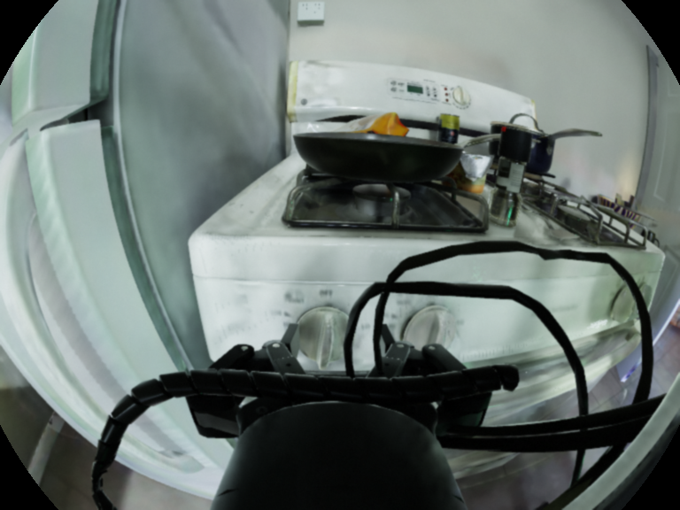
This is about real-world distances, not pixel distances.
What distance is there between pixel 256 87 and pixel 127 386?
0.503 meters

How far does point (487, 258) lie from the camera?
0.200 metres

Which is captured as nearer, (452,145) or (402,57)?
(452,145)

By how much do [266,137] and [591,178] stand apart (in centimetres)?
157.0

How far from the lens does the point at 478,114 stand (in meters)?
0.591

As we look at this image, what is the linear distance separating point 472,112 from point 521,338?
632 mm

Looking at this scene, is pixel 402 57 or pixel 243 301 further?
pixel 402 57

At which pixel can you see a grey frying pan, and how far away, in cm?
(415, 164), 21.9 cm

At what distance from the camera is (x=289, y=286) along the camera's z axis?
0.668 ft

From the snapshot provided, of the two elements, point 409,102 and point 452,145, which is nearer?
point 452,145

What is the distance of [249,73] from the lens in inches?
14.18

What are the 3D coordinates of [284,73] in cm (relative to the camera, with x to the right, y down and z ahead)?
(-16.1, -52.9, 62.3)

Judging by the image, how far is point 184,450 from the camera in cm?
21.8

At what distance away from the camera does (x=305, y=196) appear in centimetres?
34.1

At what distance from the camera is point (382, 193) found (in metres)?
0.310

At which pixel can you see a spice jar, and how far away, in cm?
(502,216), 26.7 cm

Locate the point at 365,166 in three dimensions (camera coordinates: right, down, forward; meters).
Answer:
(0.023, -0.079, 0.225)

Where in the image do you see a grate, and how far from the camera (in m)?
(286, 217), 0.242 m

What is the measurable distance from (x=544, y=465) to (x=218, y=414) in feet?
4.175

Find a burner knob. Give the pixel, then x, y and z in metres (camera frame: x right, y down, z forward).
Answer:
(626,308), at (0.414, 0.078, 0.208)

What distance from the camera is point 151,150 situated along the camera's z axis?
0.548ft
